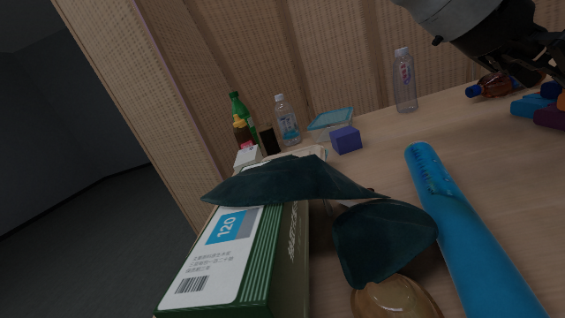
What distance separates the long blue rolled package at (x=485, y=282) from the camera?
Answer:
That's 5.9 inches.
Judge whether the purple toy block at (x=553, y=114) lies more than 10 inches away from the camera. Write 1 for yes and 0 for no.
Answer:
1
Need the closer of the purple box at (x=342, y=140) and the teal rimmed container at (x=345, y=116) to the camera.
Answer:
The purple box is nearer the lens.
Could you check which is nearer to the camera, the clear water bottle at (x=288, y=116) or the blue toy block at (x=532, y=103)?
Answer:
Should be the blue toy block.
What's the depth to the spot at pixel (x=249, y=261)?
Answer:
It's about 6.4 inches away.
